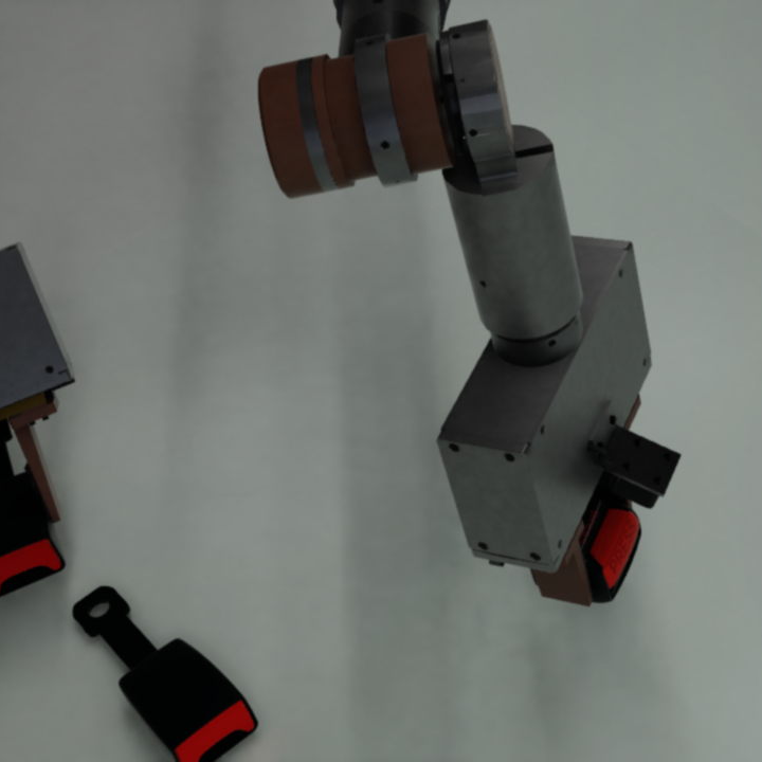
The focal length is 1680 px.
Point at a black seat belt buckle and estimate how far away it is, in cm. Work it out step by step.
Location: (207, 701)
Opposite edges: (125, 697), (192, 646)
Apparent span = √((192 - 125)² + (697 - 646)²) = 84 px
Actual span ≈ 4.7 cm
Distance = focal length × actual span / apparent span = 1680 × 4.7 / 84 = 94.0 cm
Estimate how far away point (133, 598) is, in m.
1.021
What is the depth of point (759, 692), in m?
0.864
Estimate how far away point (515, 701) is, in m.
0.898
